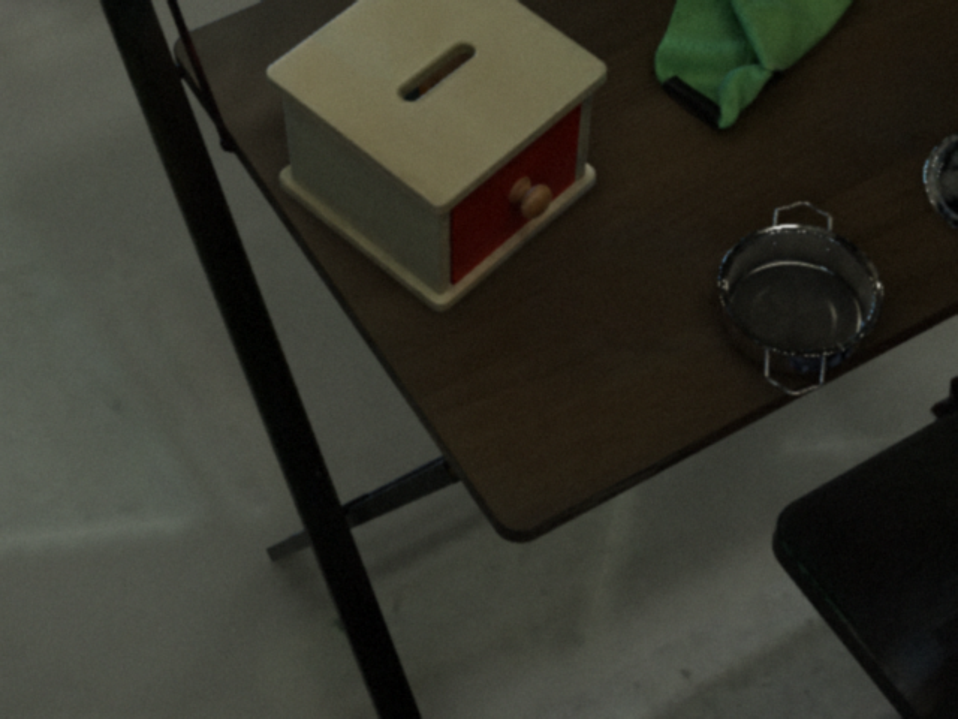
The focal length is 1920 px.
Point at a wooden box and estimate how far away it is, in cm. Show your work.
Pixel: (467, 174)
Edge pixels: (321, 28), (557, 217)
Size in pixels = sqrt((557 - 321)^2 + (217 - 28)^2) = 302 px
Real size ≈ 19.1 cm
Distance = focal length * real size / size in pixels = 1920 * 19.1 / 302 = 121.4 cm
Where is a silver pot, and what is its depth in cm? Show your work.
Pixel: (825, 298)
Edge pixels: (744, 236), (850, 355)
Size in pixels = sqrt((850 - 744)^2 + (355 - 236)^2) = 159 px
Real size ≈ 9.8 cm
Distance = focal length * real size / size in pixels = 1920 * 9.8 / 159 = 118.3 cm
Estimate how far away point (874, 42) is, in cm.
132.0
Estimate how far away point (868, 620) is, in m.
1.011
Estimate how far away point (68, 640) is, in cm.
182.0
